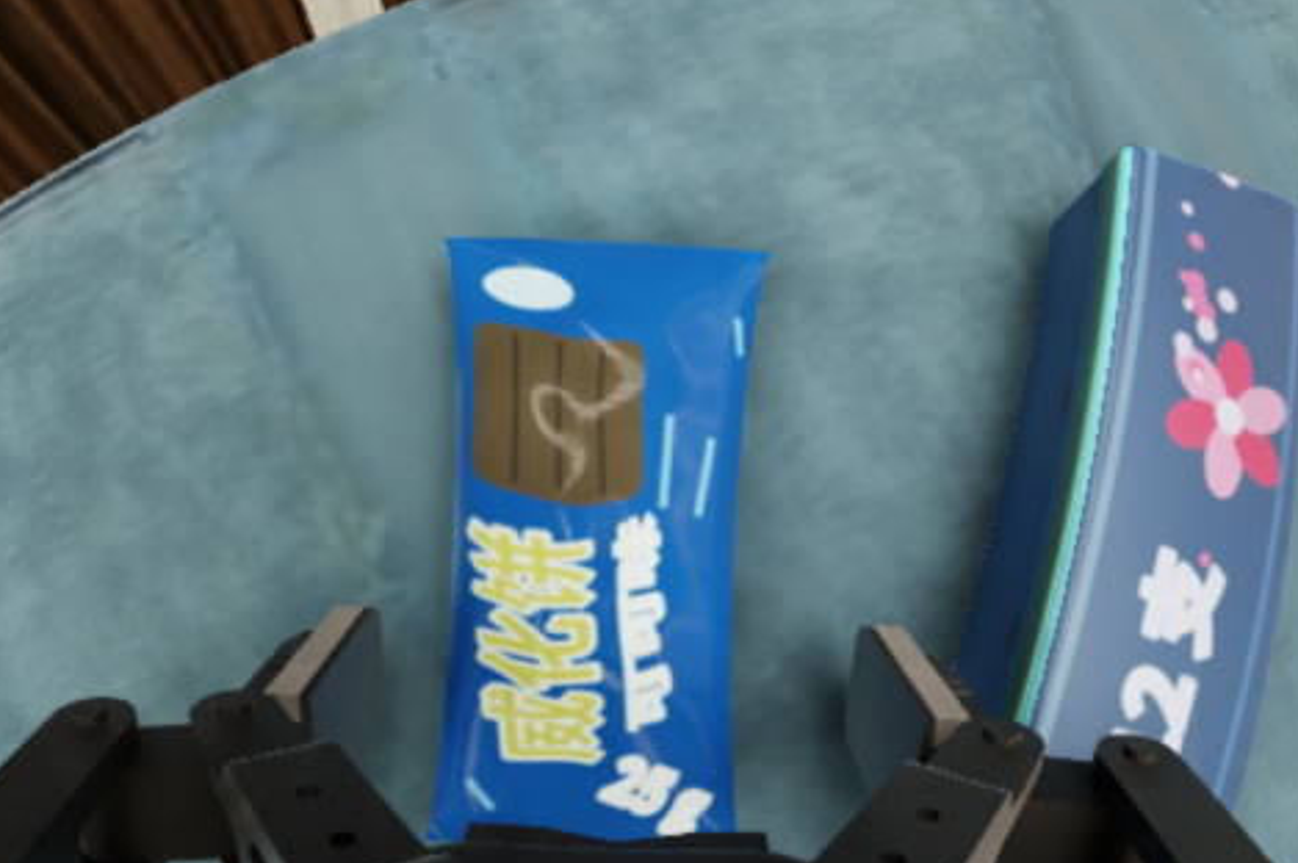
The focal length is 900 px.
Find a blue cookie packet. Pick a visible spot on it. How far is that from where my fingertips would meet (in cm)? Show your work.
Where the fingertips would meet: pixel (617, 661), depth: about 15.5 cm
Blue cookie packet: pixel (601, 629), depth: about 14.1 cm
Forward = object depth - fingertip depth = 14.1 - 15.5 = -1.4 cm
Right of the fingertips: about -0.3 cm
Down from the fingertips: about -0.8 cm
Distance = sqrt(forward^2 + right^2 + down^2) = sqrt((-1.4)^2 + (-0.3)^2 + (-0.8)^2) = 1.6 cm
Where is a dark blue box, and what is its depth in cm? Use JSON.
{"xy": [1188, 645], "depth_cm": 13.1}
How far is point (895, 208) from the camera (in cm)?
18.7
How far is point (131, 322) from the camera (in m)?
0.18
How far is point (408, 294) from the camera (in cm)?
18.2
